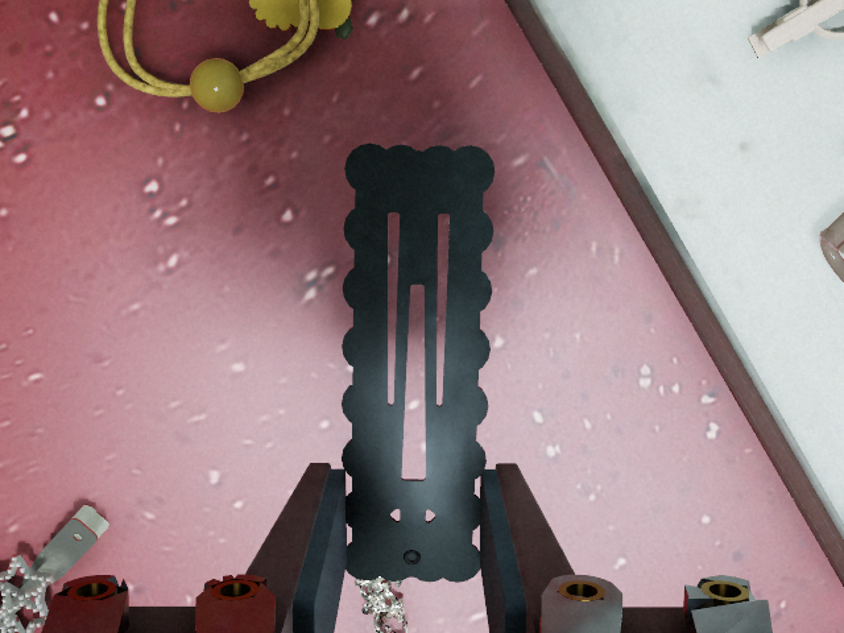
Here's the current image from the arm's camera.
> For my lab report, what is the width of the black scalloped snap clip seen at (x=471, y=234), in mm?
Probably around 26 millimeters.
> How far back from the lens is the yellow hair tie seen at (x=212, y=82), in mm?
Close to 249 millimeters.
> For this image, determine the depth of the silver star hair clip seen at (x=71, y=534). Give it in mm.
It's roughly 275 millimeters from the lens.
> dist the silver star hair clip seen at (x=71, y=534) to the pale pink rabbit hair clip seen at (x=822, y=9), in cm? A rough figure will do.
That's roughly 24 centimeters.
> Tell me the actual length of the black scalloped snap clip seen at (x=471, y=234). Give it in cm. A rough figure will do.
Best guess, 8 centimeters.
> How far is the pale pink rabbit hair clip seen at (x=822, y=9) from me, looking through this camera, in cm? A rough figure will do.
Looks like 25 centimeters.
